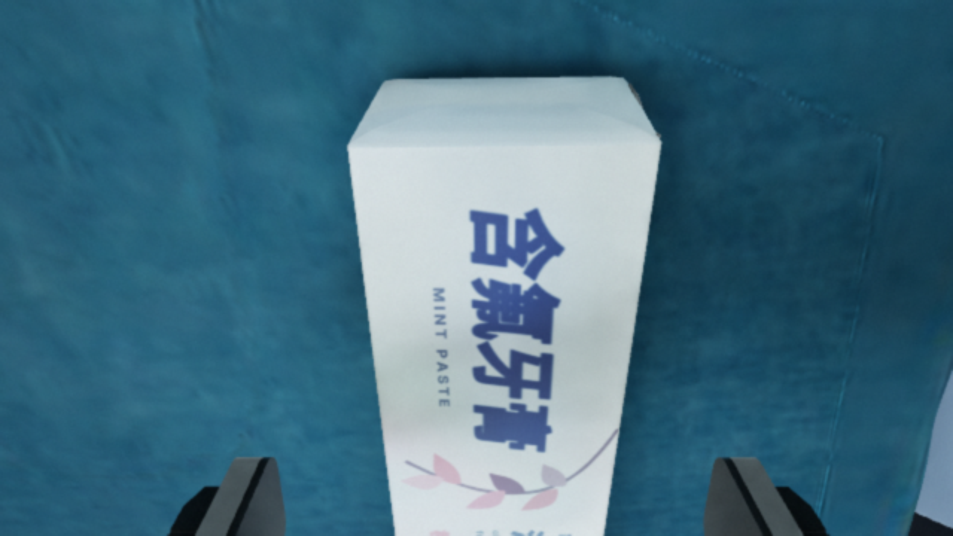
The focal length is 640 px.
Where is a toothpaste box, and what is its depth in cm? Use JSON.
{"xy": [444, 182], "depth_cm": 11.6}
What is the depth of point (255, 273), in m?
0.175
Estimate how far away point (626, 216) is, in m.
0.120
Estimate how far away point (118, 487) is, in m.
0.220
